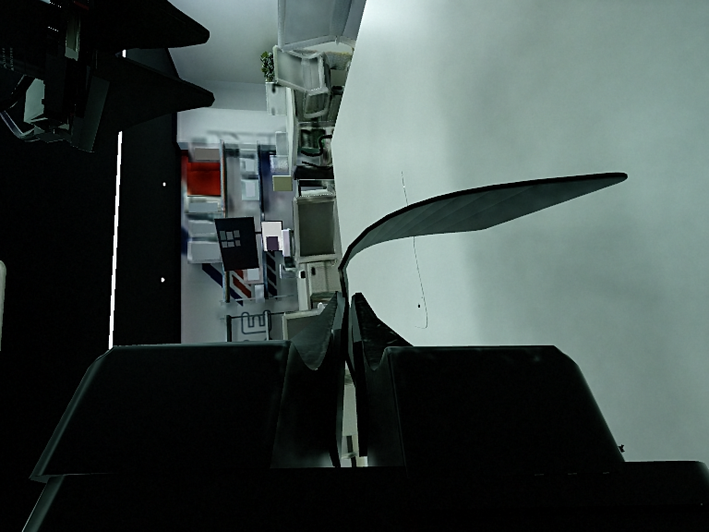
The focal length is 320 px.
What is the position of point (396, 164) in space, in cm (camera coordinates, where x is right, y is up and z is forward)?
(8.1, 19.4, 61.1)

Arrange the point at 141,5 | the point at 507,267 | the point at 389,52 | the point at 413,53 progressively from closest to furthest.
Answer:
the point at 141,5
the point at 507,267
the point at 413,53
the point at 389,52

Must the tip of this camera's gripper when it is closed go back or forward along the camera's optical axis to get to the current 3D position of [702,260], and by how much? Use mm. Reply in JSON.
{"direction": "forward", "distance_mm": 38}

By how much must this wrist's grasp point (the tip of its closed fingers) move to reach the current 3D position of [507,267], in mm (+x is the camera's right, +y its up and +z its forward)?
(164, 10, 191)

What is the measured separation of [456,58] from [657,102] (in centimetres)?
26.5

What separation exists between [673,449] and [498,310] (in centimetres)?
17.0

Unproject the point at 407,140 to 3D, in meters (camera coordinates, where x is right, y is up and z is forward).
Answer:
(0.093, 0.219, 0.556)

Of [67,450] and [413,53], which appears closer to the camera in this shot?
[67,450]

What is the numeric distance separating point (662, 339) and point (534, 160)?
0.565 feet

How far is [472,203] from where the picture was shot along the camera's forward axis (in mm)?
156

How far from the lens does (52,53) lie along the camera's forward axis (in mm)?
211

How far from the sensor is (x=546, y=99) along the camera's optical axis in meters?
0.28

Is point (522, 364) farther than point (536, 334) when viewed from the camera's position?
No

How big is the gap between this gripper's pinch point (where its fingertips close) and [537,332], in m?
0.24

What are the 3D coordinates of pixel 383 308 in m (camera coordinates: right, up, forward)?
(0.068, -0.098, 0.738)

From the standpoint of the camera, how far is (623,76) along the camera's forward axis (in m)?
0.21

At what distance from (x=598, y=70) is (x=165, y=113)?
34.1cm

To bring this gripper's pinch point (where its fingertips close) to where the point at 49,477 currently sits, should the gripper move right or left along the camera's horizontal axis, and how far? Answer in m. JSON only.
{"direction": "left", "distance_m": 0.023}

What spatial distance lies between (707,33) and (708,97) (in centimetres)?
3.4

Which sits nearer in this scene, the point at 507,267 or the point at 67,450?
the point at 67,450

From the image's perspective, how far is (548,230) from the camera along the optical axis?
28.1 cm

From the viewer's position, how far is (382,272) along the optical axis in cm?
72.9

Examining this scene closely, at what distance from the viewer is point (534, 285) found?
29.9cm

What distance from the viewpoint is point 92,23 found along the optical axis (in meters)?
0.26

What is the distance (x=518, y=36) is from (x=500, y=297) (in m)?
0.26

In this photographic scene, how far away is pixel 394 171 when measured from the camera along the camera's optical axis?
0.62 metres

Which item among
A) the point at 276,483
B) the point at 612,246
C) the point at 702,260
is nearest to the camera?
the point at 276,483
